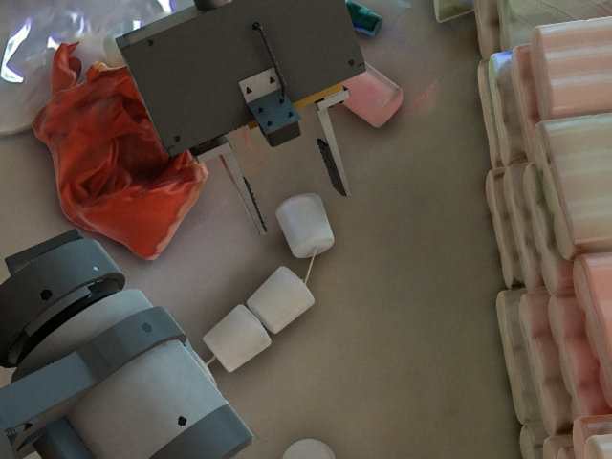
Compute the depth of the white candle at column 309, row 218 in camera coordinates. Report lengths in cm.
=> About 70.2 centimetres.
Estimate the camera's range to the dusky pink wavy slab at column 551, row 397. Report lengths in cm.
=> I'd say 60.5 centimetres.
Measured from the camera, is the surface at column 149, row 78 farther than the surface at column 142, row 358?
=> yep
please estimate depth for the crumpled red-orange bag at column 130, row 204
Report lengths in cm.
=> I'd say 69.9 centimetres.
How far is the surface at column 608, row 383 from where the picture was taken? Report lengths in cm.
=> The depth is 55.7 centimetres.
